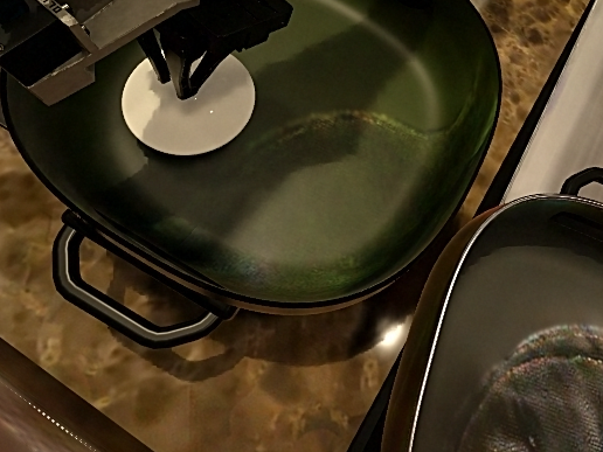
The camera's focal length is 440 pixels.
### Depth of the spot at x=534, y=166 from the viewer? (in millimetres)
~478 millimetres

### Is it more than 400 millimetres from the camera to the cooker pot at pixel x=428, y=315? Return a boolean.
false

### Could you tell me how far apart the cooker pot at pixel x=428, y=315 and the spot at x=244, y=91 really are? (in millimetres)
~220 millimetres

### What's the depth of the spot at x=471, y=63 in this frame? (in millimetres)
~360 millimetres

